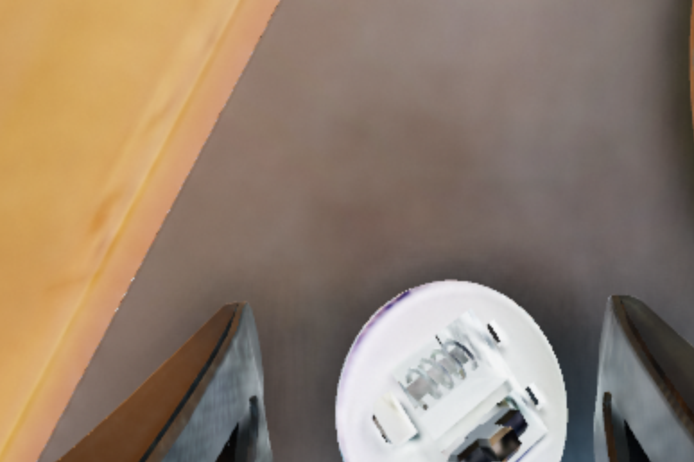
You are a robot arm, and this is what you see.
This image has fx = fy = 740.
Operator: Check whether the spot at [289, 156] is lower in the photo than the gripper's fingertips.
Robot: Nope.
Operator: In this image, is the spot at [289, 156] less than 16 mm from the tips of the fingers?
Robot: Nope.
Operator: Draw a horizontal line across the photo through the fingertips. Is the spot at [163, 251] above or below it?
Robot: Above.
